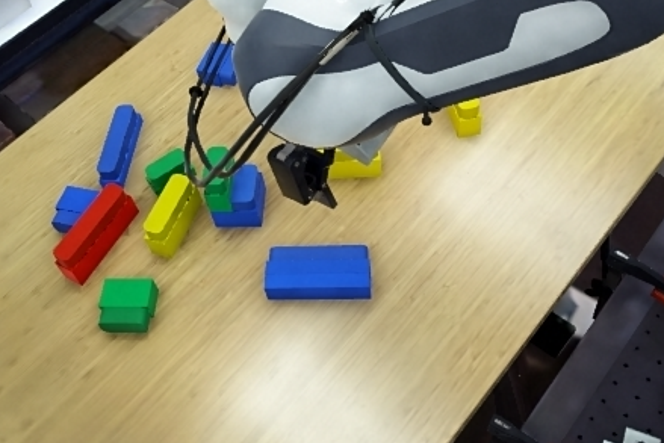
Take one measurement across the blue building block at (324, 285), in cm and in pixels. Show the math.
Physical span ≈ 12.6 cm
Endpoints: (265, 285), (370, 285)
Span in pixels = 370 − 265 = 105 px
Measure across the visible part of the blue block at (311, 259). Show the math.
Physical span ≈ 12.5 cm
Endpoints: (266, 260), (368, 258)
Span in pixels = √((368 − 266)² + (260 − 258)²) = 102 px
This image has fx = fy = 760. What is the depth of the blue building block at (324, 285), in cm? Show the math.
Distance = focal length × physical span / span in pixels = 760 × 12.6 / 105 = 91.2 cm
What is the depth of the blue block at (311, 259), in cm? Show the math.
Distance = focal length × physical span / span in pixels = 760 × 12.5 / 102 = 93.1 cm
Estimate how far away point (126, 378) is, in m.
0.91
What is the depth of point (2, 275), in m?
1.03
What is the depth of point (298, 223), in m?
1.01
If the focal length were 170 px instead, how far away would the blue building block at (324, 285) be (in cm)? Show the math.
Distance = focal length × physical span / span in pixels = 170 × 12.6 / 105 = 20.4 cm
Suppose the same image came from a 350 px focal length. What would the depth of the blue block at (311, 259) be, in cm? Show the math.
Distance = focal length × physical span / span in pixels = 350 × 12.5 / 102 = 42.9 cm
